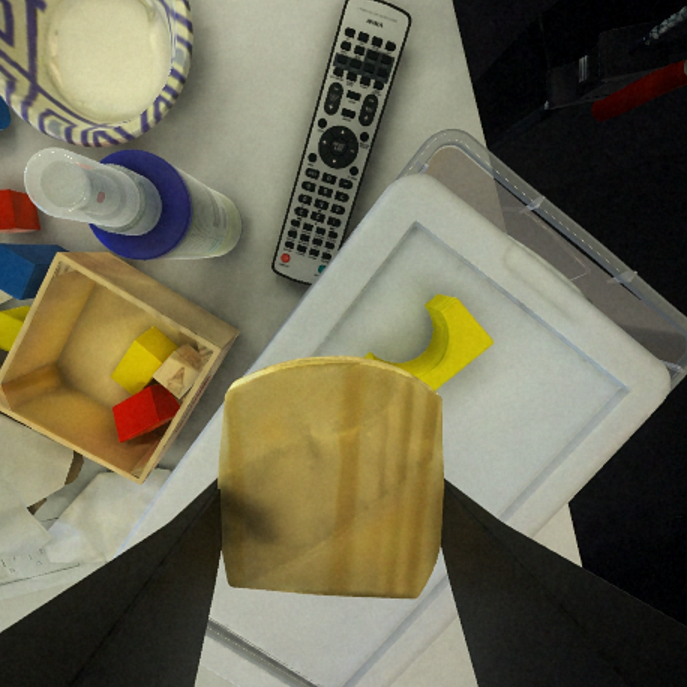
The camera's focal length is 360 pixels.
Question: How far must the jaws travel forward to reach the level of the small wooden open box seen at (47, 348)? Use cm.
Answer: The approach-axis offset between the TCP and the small wooden open box seen at (47, 348) is 18.8cm.

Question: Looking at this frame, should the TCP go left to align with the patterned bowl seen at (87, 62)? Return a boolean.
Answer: True

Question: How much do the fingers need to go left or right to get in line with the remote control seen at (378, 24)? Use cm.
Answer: The side-to-side move that centers the gripper on the remote control seen at (378, 24) is 4.0cm to the right.

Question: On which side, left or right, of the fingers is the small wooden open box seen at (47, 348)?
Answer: From the hand's current position, the small wooden open box seen at (47, 348) is to the left.

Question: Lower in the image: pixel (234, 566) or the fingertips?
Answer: In the image, pixel (234, 566) appears lower than the fingertips.

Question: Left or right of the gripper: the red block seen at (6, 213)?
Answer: The red block seen at (6, 213) lies to the gripper's left.

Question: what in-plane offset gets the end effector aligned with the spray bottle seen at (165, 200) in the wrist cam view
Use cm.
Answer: In the plane perpendicular to the gripper's axis, the tool must move to align with the spray bottle seen at (165, 200) by 7.5cm to the left and 11.1cm up.

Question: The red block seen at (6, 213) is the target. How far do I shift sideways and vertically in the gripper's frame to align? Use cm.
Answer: To center the red block seen at (6, 213) on the tool axis, the gripper moves 24.0cm to the left and 14.0cm up.

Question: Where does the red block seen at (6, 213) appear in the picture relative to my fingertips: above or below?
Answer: In the picture, the red block seen at (6, 213) is above the fingertips.

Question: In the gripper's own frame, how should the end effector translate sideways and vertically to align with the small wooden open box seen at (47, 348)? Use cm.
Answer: Aligning the claw with the small wooden open box seen at (47, 348) in the gripper frame takes 22.7cm to the left and 3.6cm up.

